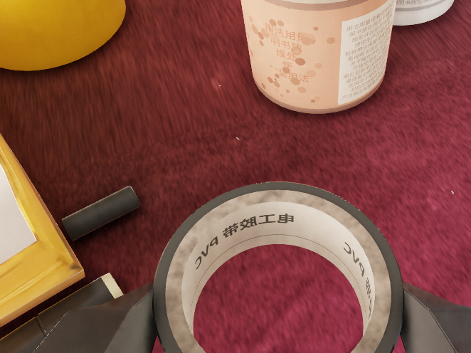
[INFO] the dark cylinder at (84, 216) size along longest axis: 3.6 centimeters.
[INFO] lens-to-dark cylinder at (84, 216) distance: 26.5 centimeters.
[INFO] width (the dark cylinder at (84, 216)): 1.2 centimeters.
